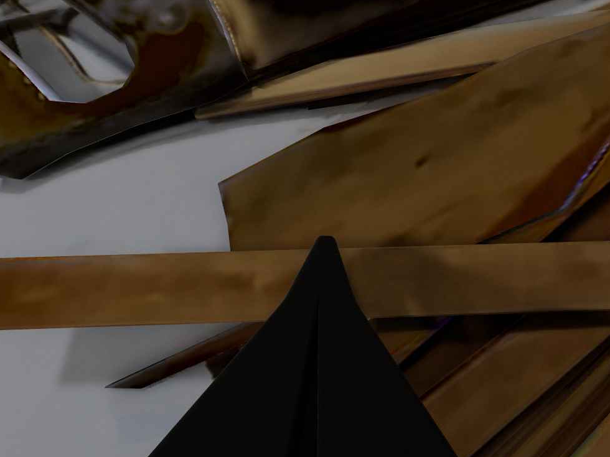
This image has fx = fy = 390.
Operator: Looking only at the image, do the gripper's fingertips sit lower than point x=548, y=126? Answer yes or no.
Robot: Yes
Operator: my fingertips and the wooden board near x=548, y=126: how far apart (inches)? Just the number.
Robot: 4.2
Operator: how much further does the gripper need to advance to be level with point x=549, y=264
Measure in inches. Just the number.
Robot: 0.3
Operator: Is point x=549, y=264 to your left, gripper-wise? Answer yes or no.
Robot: No
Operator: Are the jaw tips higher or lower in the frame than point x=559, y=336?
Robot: Higher
